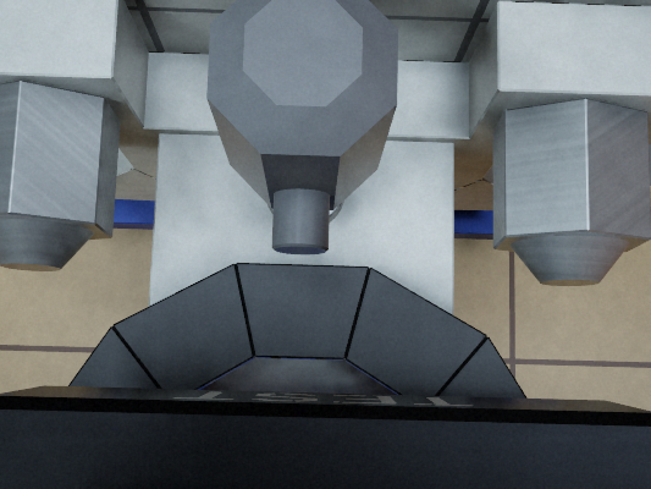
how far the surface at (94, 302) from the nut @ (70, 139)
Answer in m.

roughly 0.133 metres

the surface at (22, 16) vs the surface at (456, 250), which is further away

the surface at (456, 250)

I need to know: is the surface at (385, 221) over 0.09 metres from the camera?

yes

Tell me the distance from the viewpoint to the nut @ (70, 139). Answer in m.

roughly 0.135 metres

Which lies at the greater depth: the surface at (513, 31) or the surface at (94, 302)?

the surface at (94, 302)

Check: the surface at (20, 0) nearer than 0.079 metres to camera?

no

